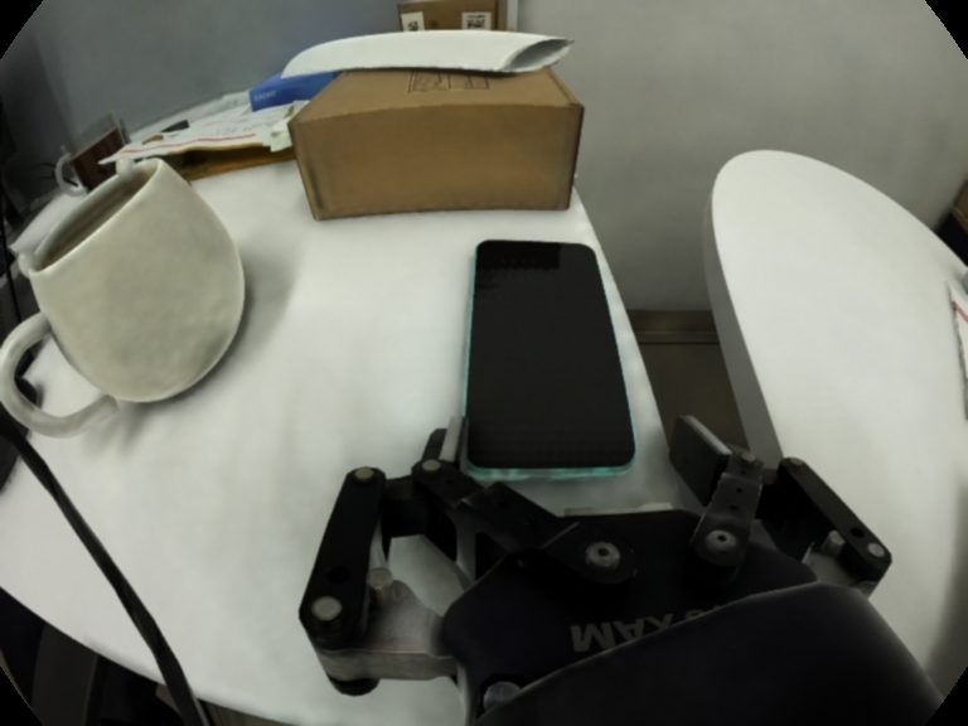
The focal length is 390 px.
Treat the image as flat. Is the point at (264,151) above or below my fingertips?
Above
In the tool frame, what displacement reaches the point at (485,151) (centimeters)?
Left 3.9 cm, then up 13.6 cm, then forward 9.4 cm
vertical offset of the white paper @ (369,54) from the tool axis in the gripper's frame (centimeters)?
Up 25.8 cm
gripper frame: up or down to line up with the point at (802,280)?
Up
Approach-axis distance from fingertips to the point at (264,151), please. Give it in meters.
0.210 m
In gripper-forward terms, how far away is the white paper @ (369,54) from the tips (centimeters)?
16.8 cm
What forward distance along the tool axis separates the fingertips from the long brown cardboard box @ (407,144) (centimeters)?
8.6 cm
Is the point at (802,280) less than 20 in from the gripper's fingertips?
Yep
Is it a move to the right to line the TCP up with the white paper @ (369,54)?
Nope
